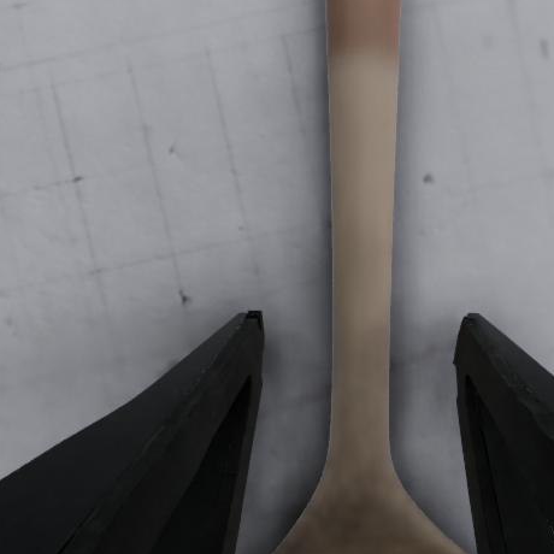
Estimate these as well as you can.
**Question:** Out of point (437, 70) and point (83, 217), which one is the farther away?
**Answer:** point (83, 217)

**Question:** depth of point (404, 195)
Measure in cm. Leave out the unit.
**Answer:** 10.0

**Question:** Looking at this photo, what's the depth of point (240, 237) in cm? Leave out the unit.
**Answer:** 11.1

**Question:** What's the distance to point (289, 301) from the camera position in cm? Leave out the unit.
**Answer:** 11.1

